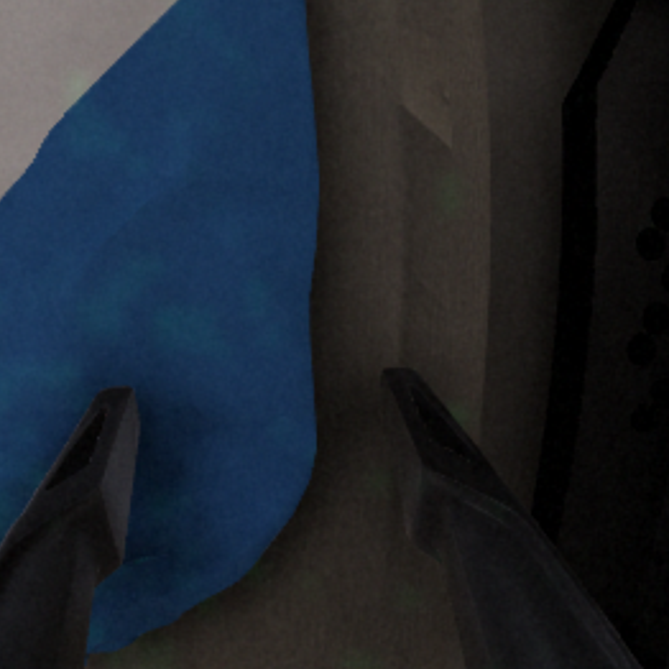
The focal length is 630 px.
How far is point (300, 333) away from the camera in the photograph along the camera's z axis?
96mm

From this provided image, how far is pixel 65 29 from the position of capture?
0.285ft

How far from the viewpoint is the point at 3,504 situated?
9.7 cm

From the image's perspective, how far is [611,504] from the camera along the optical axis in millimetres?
333

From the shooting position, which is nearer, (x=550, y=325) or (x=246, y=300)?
(x=246, y=300)

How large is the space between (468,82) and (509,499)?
7.7 cm

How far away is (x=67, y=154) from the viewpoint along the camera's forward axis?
0.300 feet

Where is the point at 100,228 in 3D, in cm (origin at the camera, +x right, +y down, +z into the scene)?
(-3.6, -1.7, 9.2)

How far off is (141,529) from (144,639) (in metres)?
0.029

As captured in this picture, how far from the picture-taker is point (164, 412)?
100 millimetres

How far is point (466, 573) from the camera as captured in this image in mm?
67

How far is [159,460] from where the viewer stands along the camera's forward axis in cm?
10.2

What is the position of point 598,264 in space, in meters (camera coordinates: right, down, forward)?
(0.142, -0.037, 0.316)

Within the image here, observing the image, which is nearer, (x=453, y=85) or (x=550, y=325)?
(x=453, y=85)

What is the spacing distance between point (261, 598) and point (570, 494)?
0.894 feet

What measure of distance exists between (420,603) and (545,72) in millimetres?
372

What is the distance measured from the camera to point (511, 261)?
41.2 cm

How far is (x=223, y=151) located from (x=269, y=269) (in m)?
0.019

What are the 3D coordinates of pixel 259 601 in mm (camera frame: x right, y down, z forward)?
(-13, 51, 113)
